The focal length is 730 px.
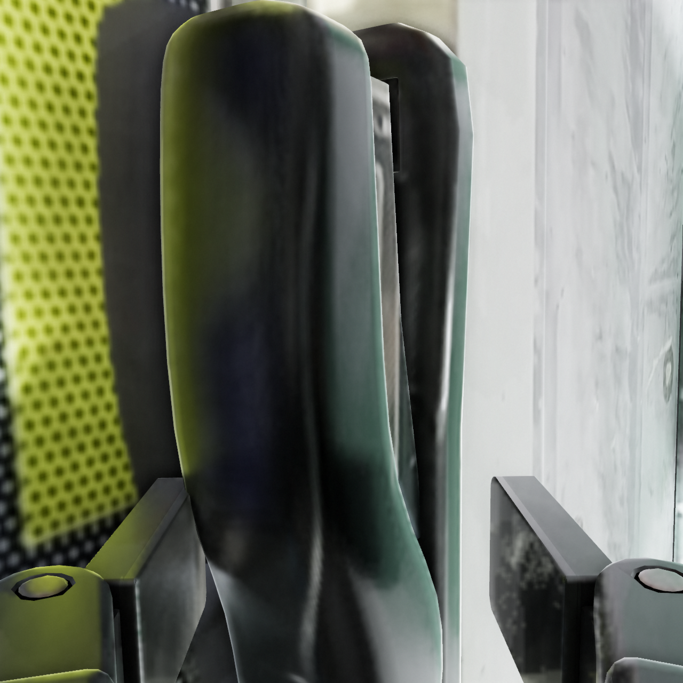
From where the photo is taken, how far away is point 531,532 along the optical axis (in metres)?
0.091

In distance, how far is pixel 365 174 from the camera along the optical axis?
0.318 ft

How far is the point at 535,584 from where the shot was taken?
9.0 centimetres

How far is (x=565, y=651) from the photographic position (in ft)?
0.259

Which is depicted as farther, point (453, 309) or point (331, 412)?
point (453, 309)

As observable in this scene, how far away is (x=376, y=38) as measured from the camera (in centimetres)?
12.1

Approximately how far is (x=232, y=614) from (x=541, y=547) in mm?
52

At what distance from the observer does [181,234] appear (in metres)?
0.098

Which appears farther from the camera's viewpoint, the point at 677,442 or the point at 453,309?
the point at 677,442

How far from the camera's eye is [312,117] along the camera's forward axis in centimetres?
8.8

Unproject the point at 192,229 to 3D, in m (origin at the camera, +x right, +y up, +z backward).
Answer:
(-0.020, 0.015, -0.097)

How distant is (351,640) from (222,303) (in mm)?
51

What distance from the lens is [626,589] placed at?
0.222 feet

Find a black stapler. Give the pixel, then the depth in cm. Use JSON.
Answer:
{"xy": [348, 224], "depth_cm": 9.4}

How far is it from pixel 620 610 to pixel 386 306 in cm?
5.9

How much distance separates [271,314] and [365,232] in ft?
0.059

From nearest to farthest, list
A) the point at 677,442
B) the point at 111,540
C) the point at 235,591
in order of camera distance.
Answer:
1. the point at 111,540
2. the point at 235,591
3. the point at 677,442

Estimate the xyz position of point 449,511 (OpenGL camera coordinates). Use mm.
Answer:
(19, -29, -126)
